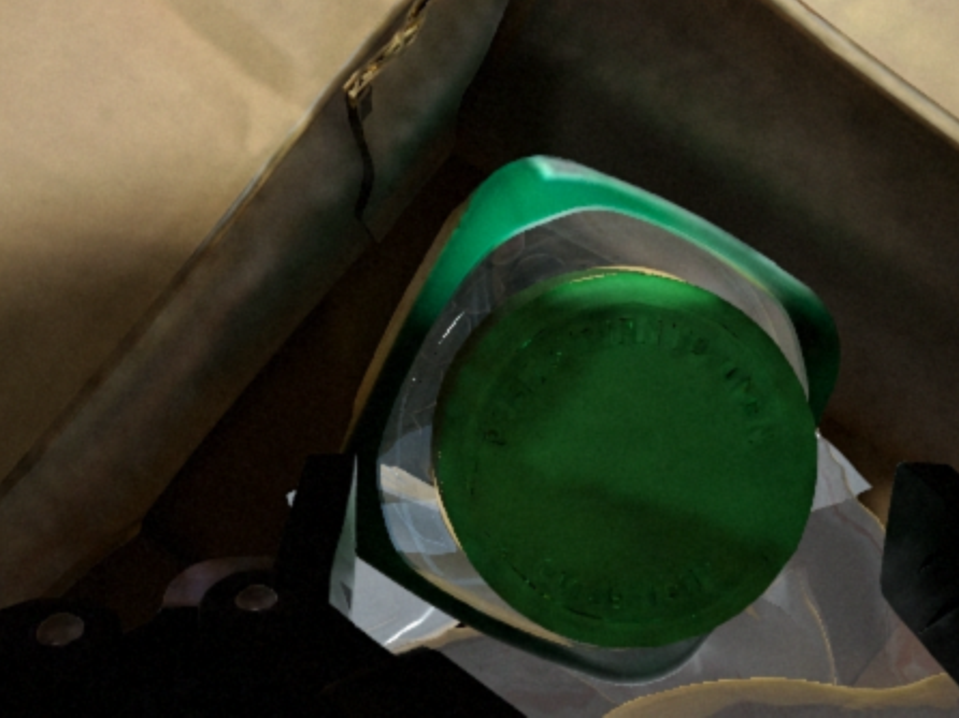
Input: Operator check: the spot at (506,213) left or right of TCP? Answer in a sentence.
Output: The side of the gripper that the spot at (506,213) is on is the left.
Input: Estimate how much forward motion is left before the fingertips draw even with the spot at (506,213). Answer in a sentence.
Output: Ignoring sideways offset, the spot at (506,213) is ahead of the fingertips along the approach axis by 3.8 centimetres.
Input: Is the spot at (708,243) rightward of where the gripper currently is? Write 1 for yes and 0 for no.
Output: 1
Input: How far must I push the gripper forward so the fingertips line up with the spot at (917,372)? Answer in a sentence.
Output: The forward distance from the fingertips along the approach axis to the spot at (917,372) is 7.6 centimetres.
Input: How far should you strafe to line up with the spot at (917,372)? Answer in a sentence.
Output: Measured sideways from the fingers, the position of the spot at (917,372) is 8.4 centimetres right.
